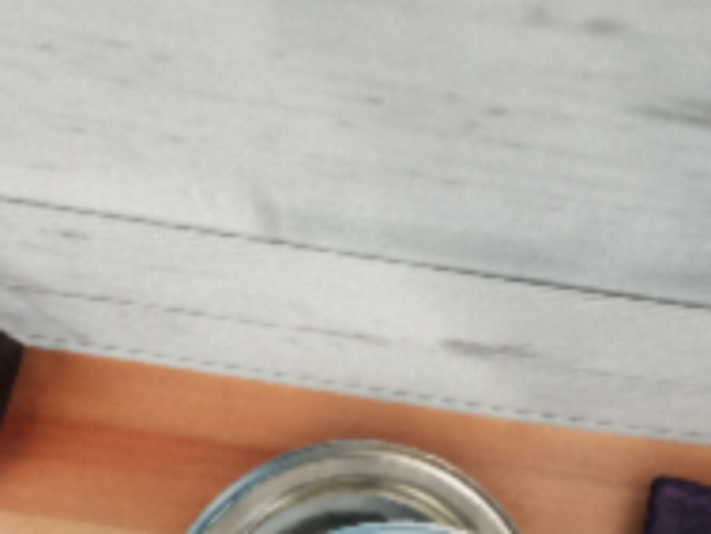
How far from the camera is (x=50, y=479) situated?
248 millimetres

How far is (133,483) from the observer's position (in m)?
0.246

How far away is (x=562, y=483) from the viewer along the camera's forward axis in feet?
0.785

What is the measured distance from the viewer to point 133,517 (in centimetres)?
24.3

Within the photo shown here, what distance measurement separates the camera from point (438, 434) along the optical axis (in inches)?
9.69

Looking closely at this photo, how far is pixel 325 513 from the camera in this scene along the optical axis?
18.6 centimetres

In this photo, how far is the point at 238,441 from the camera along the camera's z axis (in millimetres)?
249

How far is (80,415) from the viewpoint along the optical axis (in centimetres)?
25.4

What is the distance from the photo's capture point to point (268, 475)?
0.712 ft
